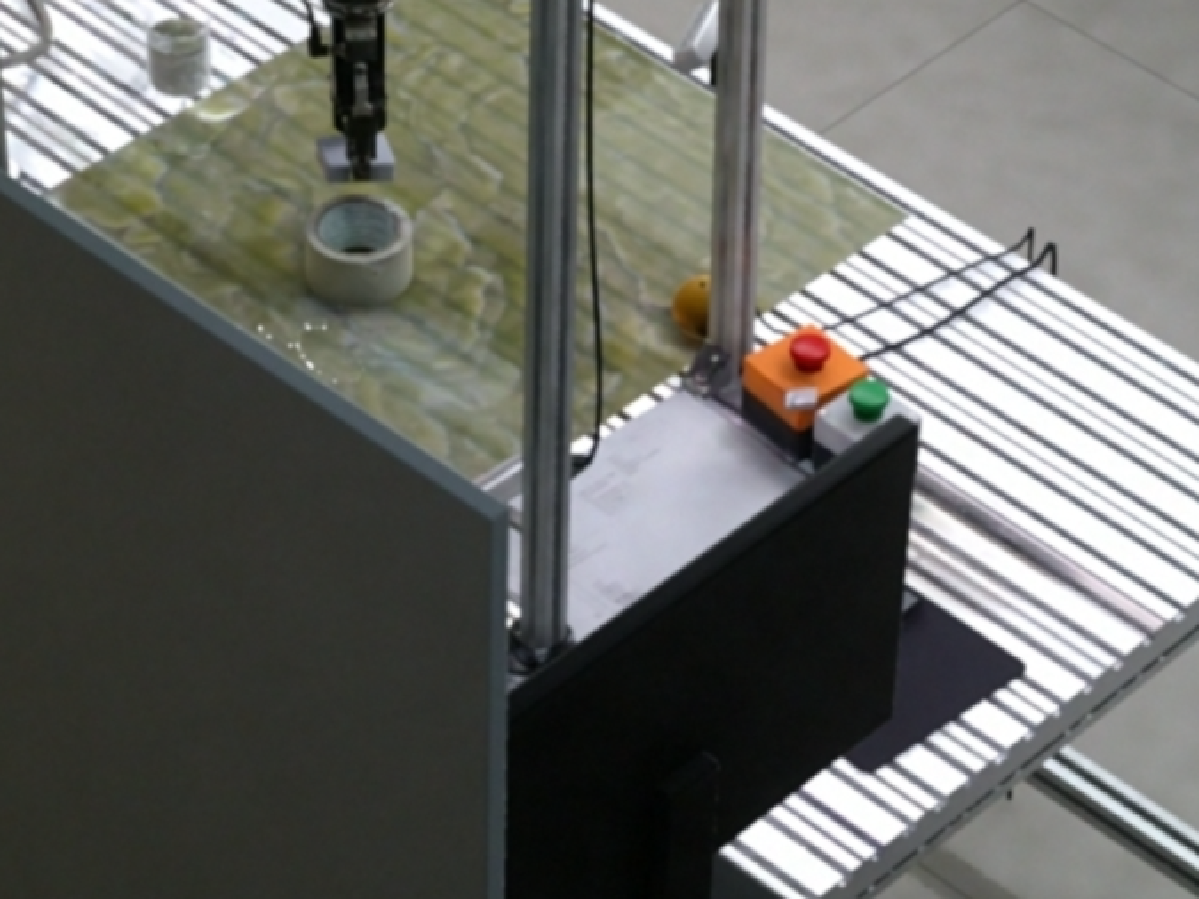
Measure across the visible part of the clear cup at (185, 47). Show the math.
True size ≈ 6.3 cm
Edges: (146, 47), (210, 47)
Size in pixels = 210 - 146 = 64 px
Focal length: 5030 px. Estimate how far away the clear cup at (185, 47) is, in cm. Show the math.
Depth = focal length × true size / size in pixels = 5030 × 6.3 / 64 = 495.1 cm
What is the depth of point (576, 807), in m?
3.813
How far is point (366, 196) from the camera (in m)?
4.709
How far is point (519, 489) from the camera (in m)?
4.250
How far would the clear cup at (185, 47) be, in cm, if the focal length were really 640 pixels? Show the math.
Depth = focal length × true size / size in pixels = 640 × 6.3 / 64 = 63.0 cm
